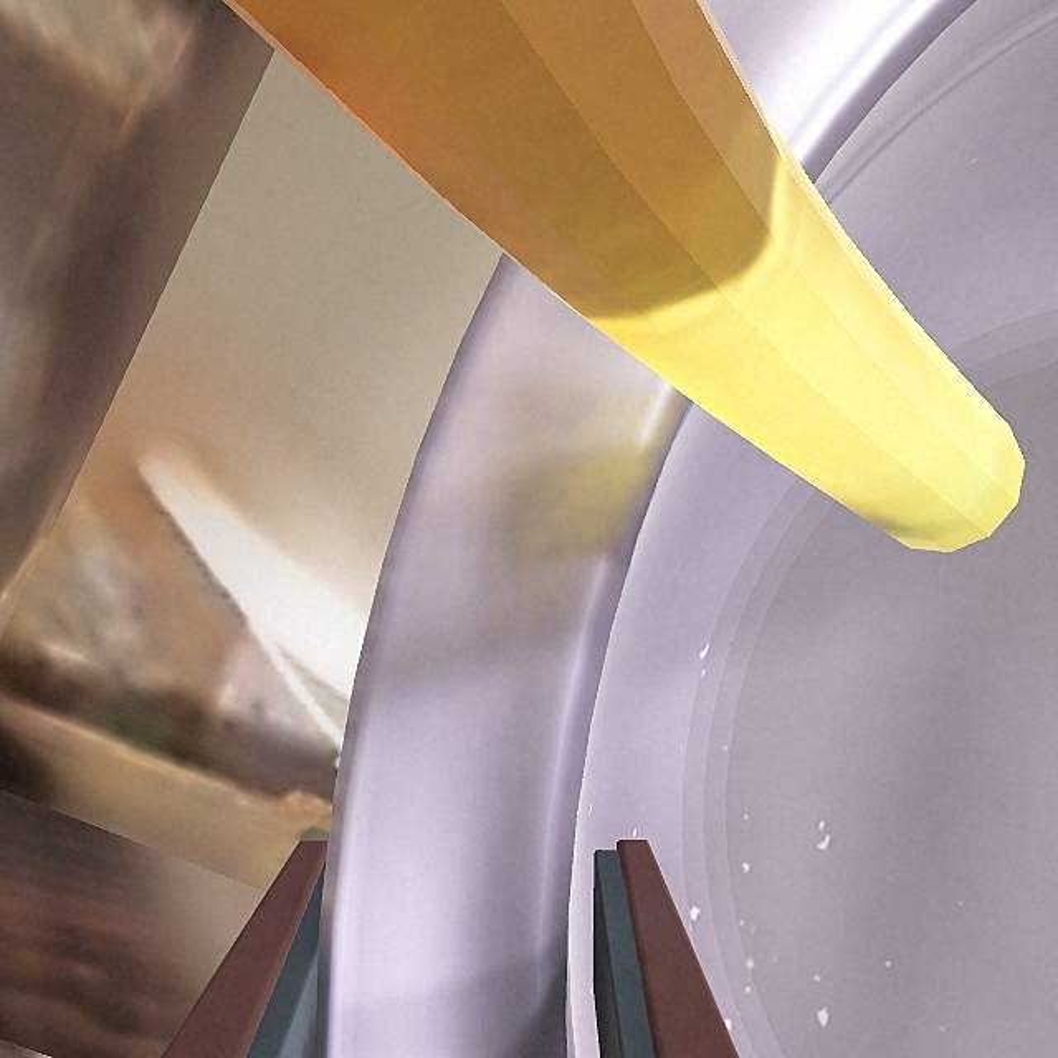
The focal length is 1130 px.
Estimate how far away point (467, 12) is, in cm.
4.5
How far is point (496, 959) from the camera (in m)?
0.122
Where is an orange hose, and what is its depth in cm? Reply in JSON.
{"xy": [625, 169], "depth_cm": 5.9}
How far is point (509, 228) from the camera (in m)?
0.064
